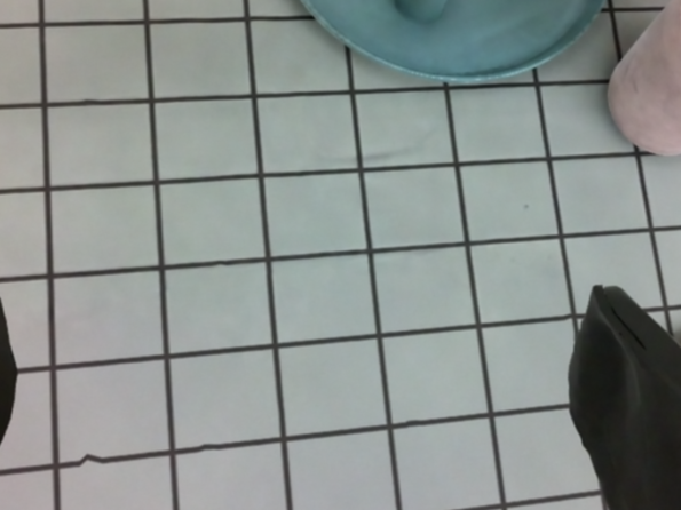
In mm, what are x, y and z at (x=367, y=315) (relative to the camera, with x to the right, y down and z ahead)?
(13, 27, 351)

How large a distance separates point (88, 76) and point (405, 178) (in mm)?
154

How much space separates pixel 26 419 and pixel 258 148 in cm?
15.3

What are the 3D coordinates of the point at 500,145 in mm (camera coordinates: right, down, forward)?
(78, -54, 375)

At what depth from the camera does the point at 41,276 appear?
13.12 inches

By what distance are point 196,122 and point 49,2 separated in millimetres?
88

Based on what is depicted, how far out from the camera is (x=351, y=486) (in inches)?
13.26

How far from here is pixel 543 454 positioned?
352 mm

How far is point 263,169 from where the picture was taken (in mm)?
354

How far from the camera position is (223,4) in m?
0.366

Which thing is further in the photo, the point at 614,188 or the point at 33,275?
the point at 614,188

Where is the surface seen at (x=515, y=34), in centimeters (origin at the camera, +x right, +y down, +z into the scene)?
(8.8, -11.1, 38.3)

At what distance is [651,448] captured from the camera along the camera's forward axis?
0.110 metres

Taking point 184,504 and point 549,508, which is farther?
point 549,508

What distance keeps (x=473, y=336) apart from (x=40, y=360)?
0.625 feet

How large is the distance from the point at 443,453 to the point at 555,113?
0.174 metres

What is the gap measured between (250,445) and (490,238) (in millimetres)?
146

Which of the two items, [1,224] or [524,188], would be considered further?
[524,188]

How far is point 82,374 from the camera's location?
32.8 cm

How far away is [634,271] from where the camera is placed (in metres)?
0.374

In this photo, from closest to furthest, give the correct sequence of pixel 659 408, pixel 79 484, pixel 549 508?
pixel 659 408
pixel 79 484
pixel 549 508

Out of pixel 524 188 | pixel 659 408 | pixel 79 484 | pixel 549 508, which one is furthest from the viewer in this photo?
pixel 524 188

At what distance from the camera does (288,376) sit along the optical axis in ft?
1.118
